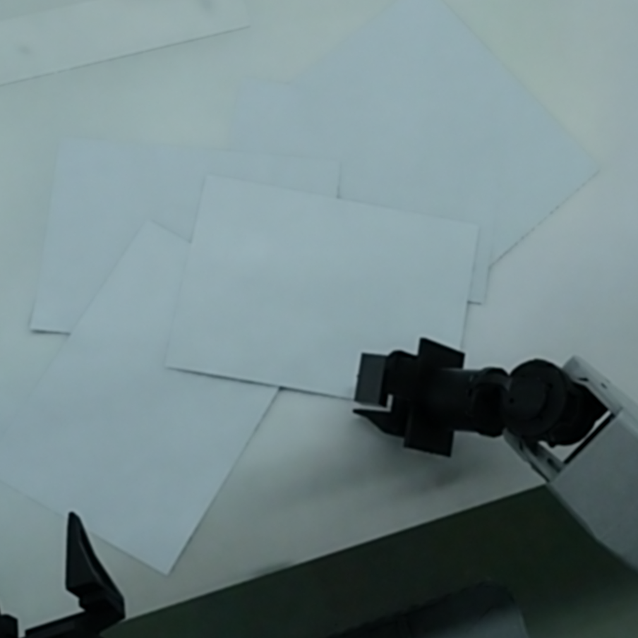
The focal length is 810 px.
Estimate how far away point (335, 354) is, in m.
0.845
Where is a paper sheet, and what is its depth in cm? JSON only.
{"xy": [389, 289], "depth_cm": 86.4}
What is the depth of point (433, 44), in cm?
92.2
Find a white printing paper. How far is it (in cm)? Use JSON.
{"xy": [432, 39], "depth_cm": 92.2}
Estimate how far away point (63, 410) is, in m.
0.814
